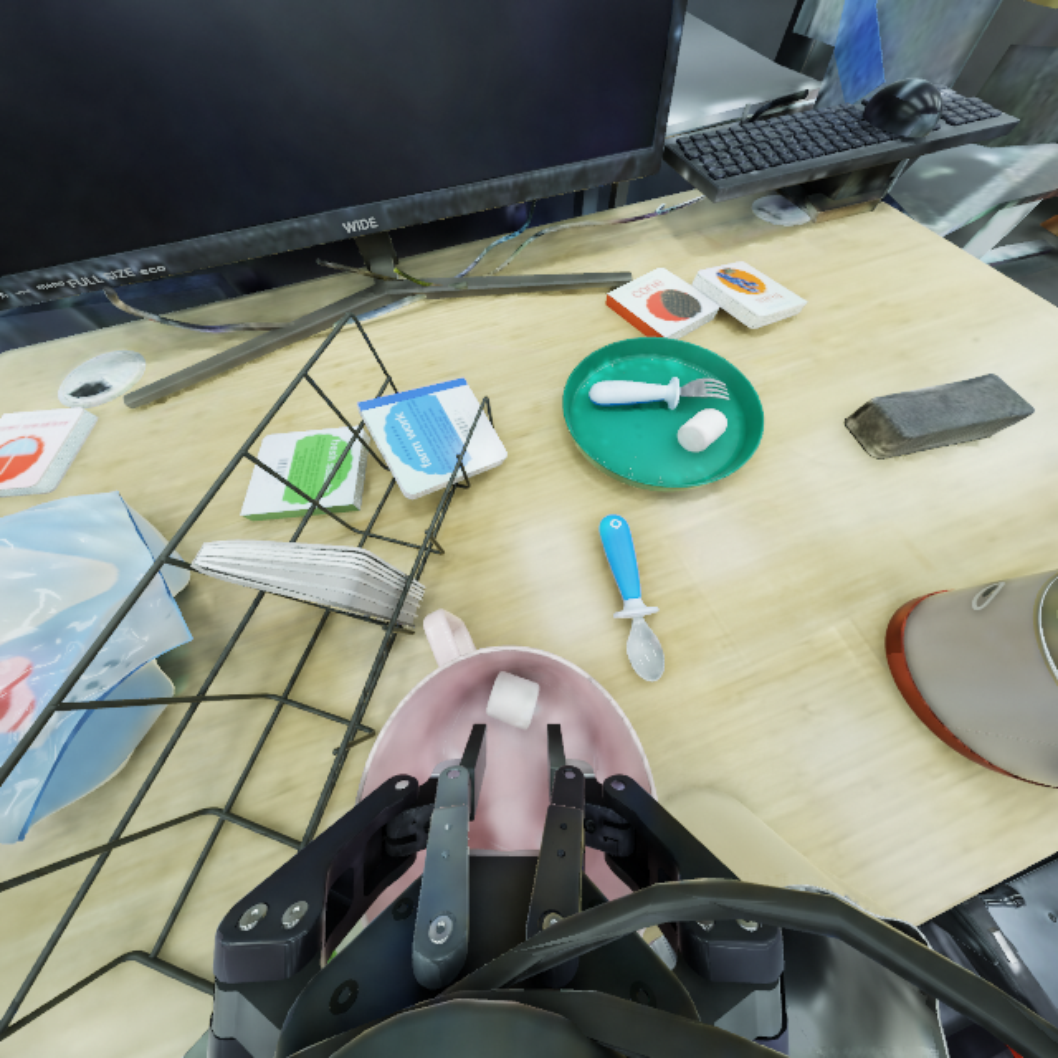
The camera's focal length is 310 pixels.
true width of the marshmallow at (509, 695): 2.8 cm.
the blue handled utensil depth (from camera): 23.1 cm.
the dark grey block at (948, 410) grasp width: 5.5 cm.
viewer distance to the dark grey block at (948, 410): 27.2 cm.
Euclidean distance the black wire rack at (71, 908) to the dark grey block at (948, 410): 65.7 cm.
